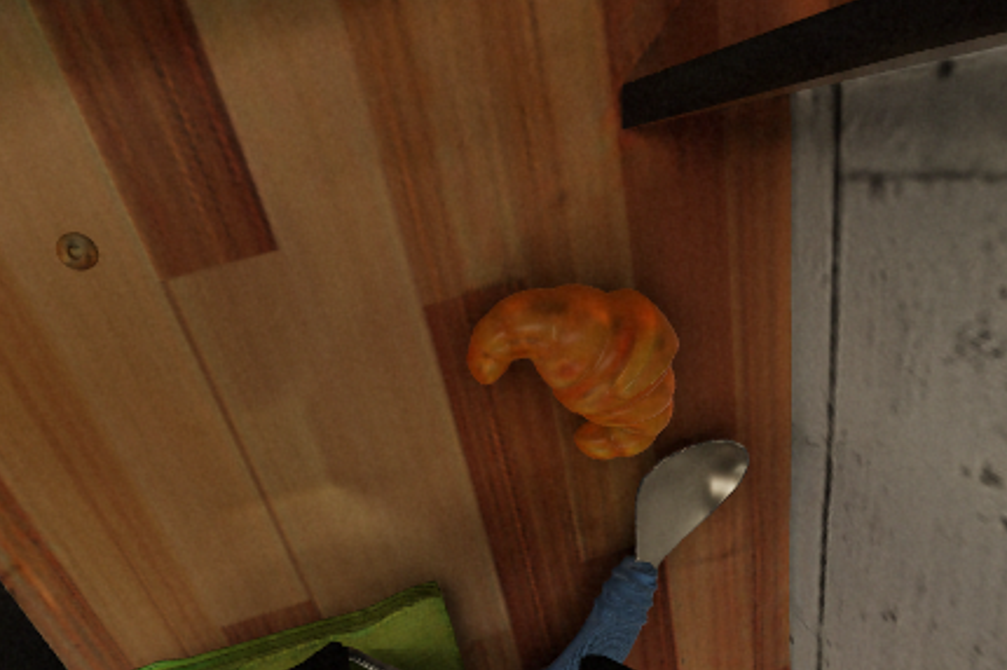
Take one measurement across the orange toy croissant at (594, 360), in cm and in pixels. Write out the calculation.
True size ≈ 5.6 cm
Endpoints: (503, 299), (671, 412)
Size in the image = sqrt((671 - 503)^2 + (412 - 299)^2) = 202 px
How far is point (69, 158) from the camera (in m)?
0.107
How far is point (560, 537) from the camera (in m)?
0.161
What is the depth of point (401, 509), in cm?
14.8
